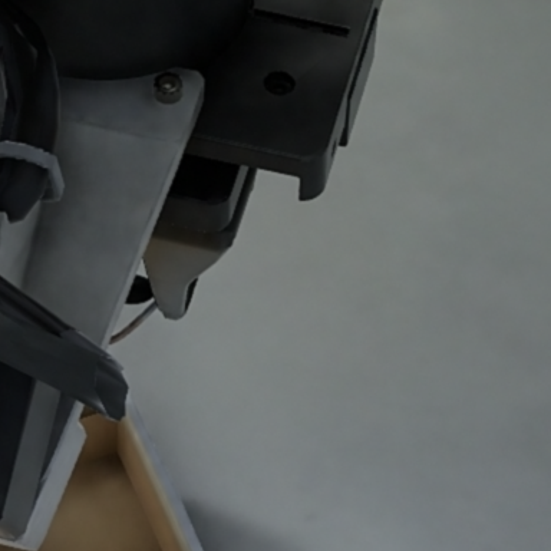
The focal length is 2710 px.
- Would you say the point at 32,429 or the point at 223,290 is farther from the camera?
- the point at 223,290
- camera to the point at 15,81 distance pls
Round it. Don't use digits.
- eighteen inches
- Estimate the distance between the camera and the point at 55,547. Round it. Don't use digits.
- twenty-four inches
- How far is the point at 345,329 from me, looking through this camera? Round it. Don't use digits.
- twenty-six inches
- what depth is the point at 313,122 at
Round it. Don't use digits.
- twenty inches
